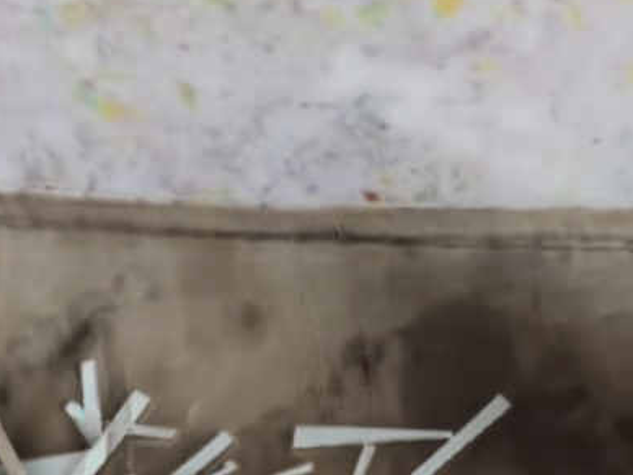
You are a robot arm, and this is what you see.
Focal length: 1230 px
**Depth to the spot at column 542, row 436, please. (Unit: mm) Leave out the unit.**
274

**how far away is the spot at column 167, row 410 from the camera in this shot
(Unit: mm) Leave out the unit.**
279

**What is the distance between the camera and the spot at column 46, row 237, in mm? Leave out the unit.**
290

